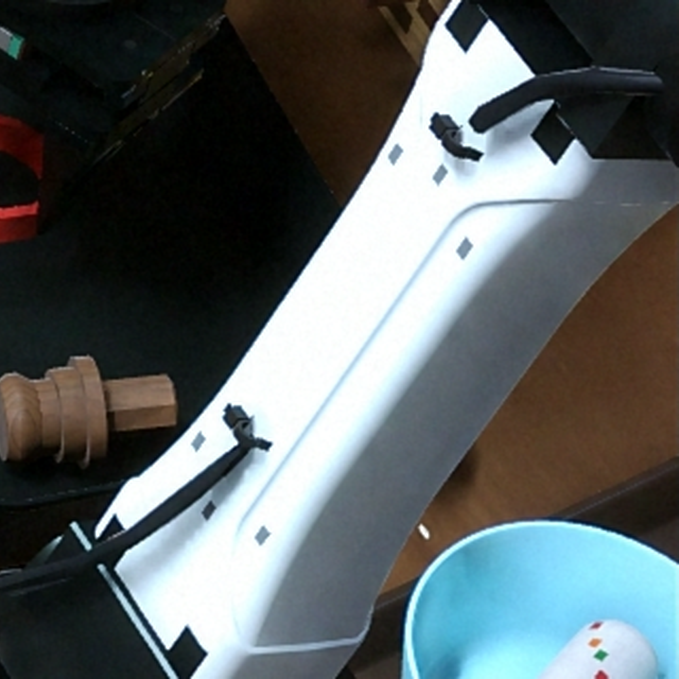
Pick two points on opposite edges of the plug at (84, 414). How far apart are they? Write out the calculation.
True size ≈ 3.7 cm
Endpoints: (84, 356), (84, 468)
Apparent size = 468 − 356 = 112 px
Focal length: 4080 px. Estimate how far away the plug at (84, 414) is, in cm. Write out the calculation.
Depth = focal length × true size / apparent size = 4080 × 3.7 / 112 = 134.8 cm
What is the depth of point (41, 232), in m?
1.370
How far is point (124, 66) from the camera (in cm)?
128.8
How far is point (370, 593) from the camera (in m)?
1.066
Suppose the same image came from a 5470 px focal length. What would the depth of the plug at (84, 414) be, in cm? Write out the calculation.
Depth = focal length × true size / apparent size = 5470 × 3.7 / 112 = 180.7 cm
